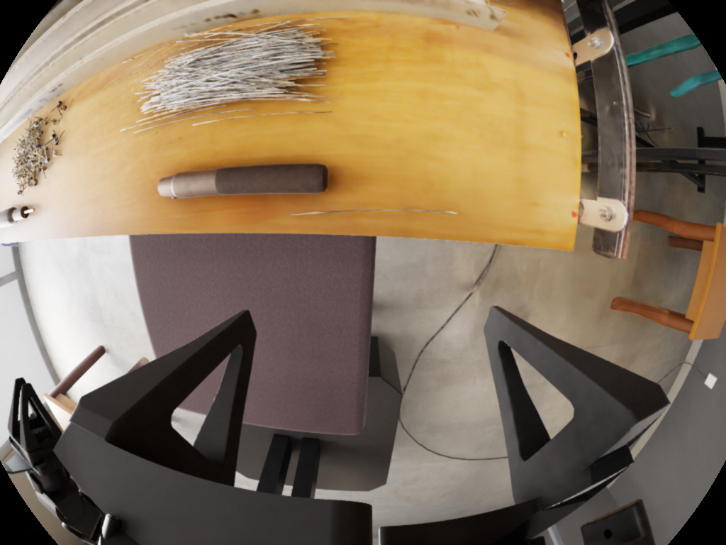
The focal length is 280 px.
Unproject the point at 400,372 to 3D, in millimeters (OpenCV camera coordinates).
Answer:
(135, 360, 970)

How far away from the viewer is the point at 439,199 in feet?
0.423

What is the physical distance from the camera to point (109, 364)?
1.009 m

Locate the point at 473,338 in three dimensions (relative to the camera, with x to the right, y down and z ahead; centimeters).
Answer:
(39.2, 23.6, 93.1)

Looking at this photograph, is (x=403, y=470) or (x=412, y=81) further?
(x=403, y=470)

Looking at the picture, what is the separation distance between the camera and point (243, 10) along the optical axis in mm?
89

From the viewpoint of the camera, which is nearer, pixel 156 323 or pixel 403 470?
pixel 156 323

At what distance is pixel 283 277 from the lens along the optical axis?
337 millimetres

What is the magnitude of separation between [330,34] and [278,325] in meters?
0.329

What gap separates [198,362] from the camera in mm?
70

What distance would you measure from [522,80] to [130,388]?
201 millimetres

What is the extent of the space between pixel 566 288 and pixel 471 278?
42.6 centimetres

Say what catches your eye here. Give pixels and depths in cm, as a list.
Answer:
- metal bracket [611,217]: 10.2 cm

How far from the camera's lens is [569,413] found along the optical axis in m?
1.093

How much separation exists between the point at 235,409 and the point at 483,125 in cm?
16.6

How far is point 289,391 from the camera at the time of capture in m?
0.390

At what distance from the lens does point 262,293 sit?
0.343 meters
